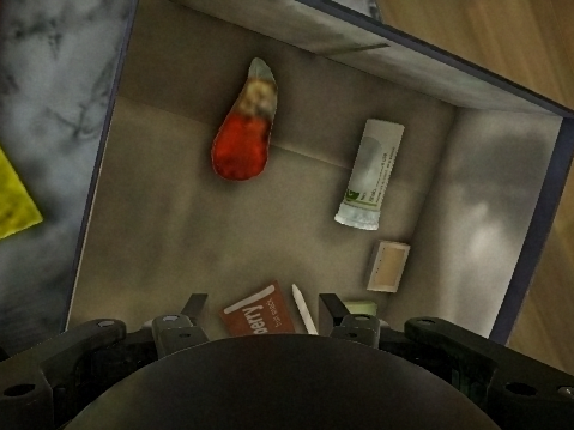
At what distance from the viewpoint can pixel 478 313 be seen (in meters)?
0.338

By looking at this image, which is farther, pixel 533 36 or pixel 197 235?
pixel 533 36

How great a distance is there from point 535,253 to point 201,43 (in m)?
0.261

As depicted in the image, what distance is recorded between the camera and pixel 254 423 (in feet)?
0.116

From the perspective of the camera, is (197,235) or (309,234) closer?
(197,235)

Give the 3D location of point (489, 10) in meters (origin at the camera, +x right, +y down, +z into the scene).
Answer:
(0.528, -0.537, 1.210)

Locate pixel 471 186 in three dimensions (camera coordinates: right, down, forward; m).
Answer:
(0.143, -0.022, 0.358)

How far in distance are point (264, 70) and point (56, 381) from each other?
0.768 ft

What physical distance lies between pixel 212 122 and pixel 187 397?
0.284 meters

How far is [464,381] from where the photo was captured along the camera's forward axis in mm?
119

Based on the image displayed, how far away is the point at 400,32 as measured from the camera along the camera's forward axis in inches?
8.81

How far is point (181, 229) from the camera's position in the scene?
1.058ft

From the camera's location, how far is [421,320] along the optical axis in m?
0.141

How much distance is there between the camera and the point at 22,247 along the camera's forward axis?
288 millimetres

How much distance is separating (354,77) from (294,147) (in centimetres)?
7.0

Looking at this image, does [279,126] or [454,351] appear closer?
[454,351]

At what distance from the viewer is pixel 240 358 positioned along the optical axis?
4.8 cm
